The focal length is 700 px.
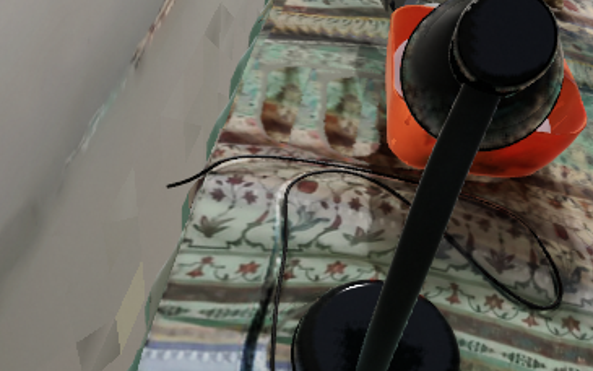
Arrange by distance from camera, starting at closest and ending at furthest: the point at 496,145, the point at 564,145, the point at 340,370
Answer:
the point at 496,145 → the point at 340,370 → the point at 564,145

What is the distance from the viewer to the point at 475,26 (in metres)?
0.427

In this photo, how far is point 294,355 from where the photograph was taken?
2.087 feet

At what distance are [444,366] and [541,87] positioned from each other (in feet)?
0.876

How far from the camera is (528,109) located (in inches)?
19.84

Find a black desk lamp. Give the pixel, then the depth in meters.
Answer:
(501,39), 0.424 meters

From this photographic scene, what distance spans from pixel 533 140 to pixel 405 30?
24.2 cm

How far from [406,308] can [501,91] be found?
168mm

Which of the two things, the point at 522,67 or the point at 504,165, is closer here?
the point at 522,67

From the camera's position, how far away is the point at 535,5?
1.380ft

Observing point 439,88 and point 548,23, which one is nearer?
point 548,23

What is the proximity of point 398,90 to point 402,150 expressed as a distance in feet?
0.383

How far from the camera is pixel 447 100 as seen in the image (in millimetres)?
507

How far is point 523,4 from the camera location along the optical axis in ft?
1.383

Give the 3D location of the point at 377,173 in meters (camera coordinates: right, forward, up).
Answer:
(0.096, 0.822, 0.014)

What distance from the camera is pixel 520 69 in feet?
1.387

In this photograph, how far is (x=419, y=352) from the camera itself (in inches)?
24.65

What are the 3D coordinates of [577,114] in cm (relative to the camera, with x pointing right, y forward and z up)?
(31.4, 76.8, 7.9)
